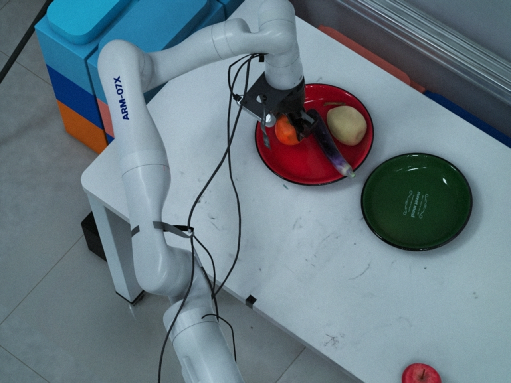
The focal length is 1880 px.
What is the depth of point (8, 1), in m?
4.785
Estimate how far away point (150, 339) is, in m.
4.292
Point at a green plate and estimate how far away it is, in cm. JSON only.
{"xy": [408, 220], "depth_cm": 378.1}
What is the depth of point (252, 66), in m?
3.993
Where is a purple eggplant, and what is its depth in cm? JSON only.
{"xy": [317, 135], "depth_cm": 384.2}
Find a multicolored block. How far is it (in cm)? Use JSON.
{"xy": [65, 92], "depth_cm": 437.0}
